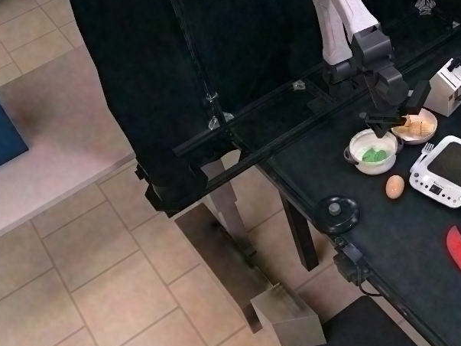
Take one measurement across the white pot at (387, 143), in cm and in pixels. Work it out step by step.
Physical size: about 12.2 cm
Edge pixels: (351, 139), (395, 161)
Size in the image = sqrt((395 - 351)^2 + (161 - 139)^2) = 49 px
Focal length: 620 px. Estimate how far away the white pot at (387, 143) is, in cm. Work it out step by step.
Distance from the camera = focal length * physical size / size in the image = 620 * 12.2 / 49 = 154.4 cm
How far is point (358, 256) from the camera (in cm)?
132.7
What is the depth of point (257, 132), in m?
1.698
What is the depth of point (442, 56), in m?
1.781
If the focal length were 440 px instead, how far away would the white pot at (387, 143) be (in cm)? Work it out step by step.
Distance from the camera = focal length * physical size / size in the image = 440 * 12.2 / 49 = 109.6 cm
